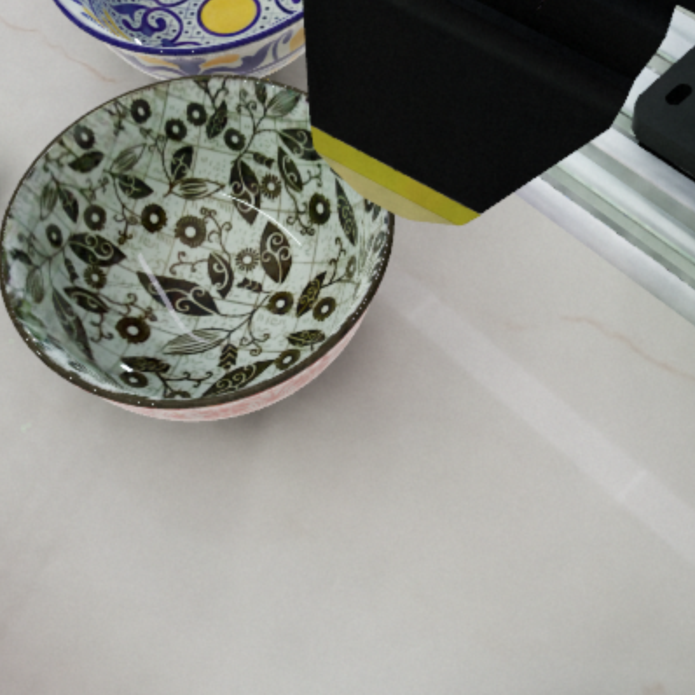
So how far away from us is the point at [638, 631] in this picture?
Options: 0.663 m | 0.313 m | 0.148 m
0.313 m
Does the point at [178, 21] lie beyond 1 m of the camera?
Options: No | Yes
No
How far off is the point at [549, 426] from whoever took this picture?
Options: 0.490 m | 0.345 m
0.345 m
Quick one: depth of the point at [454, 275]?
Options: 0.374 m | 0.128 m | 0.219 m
0.374 m
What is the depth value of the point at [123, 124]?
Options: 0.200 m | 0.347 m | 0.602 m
0.347 m
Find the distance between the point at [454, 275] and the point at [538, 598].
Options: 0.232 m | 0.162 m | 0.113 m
0.113 m
